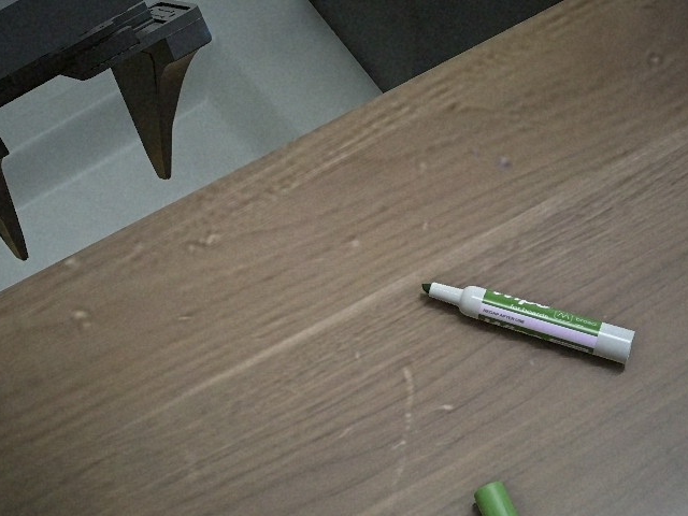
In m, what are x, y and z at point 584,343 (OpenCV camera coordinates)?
(0.127, 0.045, 1.656)

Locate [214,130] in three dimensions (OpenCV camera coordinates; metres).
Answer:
(-0.097, -0.095, 2.334)

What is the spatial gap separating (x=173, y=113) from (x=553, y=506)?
1.121 ft

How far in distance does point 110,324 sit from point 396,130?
0.20 meters

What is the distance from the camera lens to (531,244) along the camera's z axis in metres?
1.70

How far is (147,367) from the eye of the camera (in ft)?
5.43

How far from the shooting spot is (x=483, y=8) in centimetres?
223.7

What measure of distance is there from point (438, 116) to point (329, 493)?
0.778 ft

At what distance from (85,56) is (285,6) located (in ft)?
3.37

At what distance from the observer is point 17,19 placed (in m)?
1.27

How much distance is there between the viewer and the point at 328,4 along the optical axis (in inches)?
91.60

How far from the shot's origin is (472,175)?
1.72 metres

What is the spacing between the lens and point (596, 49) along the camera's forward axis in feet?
5.77

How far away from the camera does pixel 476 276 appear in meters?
1.69

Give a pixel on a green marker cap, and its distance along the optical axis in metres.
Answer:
[497, 499], 1.607 metres

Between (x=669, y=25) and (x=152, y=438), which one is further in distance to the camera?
(x=669, y=25)

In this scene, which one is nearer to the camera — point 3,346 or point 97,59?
point 97,59
